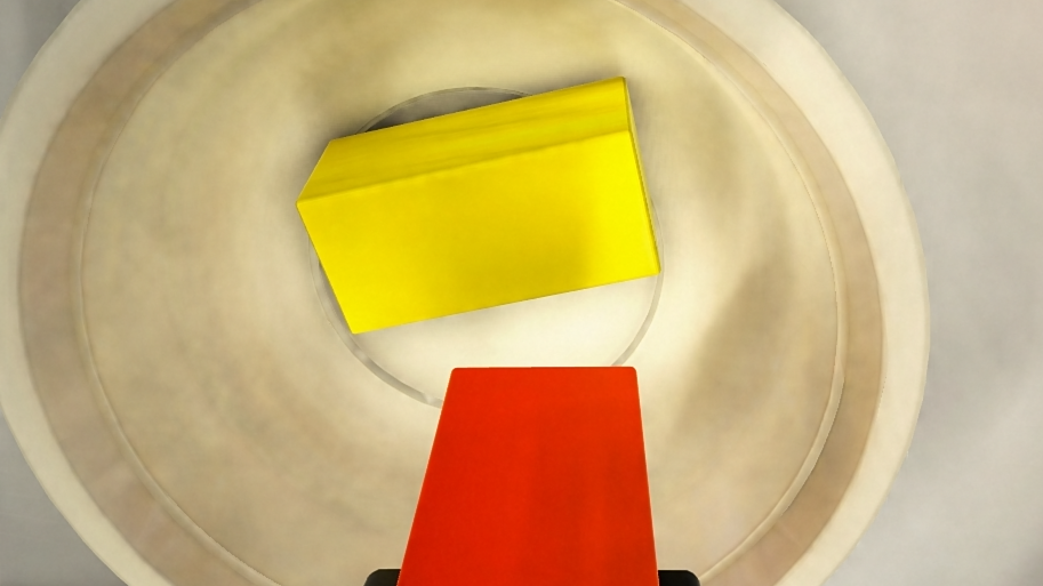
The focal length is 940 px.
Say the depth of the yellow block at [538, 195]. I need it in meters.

Approximately 0.164 m.

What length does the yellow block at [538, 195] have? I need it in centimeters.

Approximately 6.1 cm.

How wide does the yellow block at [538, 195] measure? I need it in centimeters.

Approximately 3.9 cm.

